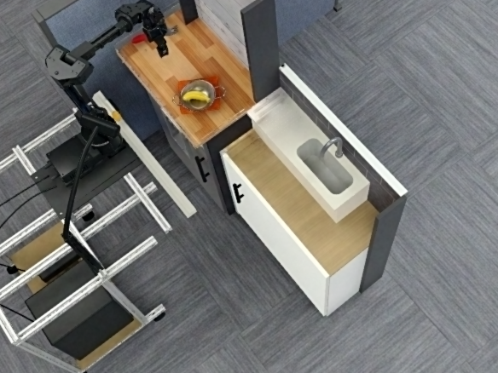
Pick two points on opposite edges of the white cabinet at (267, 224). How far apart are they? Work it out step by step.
Actual size ≈ 46.5 cm
Endpoints: (227, 175), (327, 297)
Apparent size = √((327 − 227)² + (297 − 175)²) = 158 px
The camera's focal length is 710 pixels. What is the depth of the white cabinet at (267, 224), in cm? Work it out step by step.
Distance = focal length × actual size / apparent size = 710 × 46.5 / 158 = 209.0 cm
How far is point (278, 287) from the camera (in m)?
2.337
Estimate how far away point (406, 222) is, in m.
2.401
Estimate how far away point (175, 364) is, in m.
2.254
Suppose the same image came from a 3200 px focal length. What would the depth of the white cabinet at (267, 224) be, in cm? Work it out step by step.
Distance = focal length × actual size / apparent size = 3200 × 46.5 / 158 = 941.8 cm
